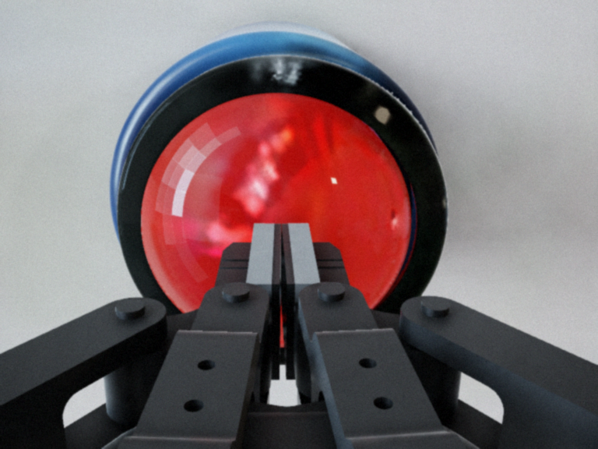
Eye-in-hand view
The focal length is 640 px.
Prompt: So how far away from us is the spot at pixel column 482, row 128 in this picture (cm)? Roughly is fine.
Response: Approximately 29 centimetres.

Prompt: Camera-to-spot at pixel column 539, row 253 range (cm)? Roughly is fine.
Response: Approximately 31 centimetres.

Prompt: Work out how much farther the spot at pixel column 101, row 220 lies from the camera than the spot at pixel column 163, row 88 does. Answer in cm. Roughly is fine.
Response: Approximately 10 centimetres.

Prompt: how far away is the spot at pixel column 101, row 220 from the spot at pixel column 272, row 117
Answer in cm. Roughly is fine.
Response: Approximately 15 centimetres.

